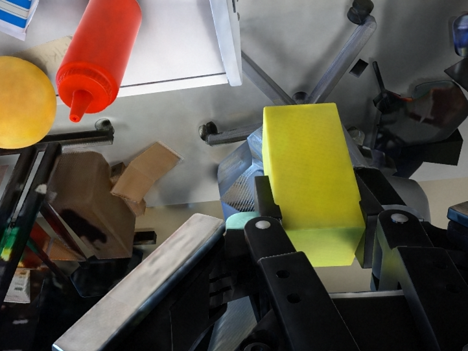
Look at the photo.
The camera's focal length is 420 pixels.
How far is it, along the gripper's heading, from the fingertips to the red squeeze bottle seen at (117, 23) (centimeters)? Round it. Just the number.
12
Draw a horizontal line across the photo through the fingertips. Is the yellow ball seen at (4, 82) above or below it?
Above.
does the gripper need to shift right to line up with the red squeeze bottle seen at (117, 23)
Nope.
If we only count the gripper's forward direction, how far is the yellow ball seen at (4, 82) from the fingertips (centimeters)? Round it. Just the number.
14
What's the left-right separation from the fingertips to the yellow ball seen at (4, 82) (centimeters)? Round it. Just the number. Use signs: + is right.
-18
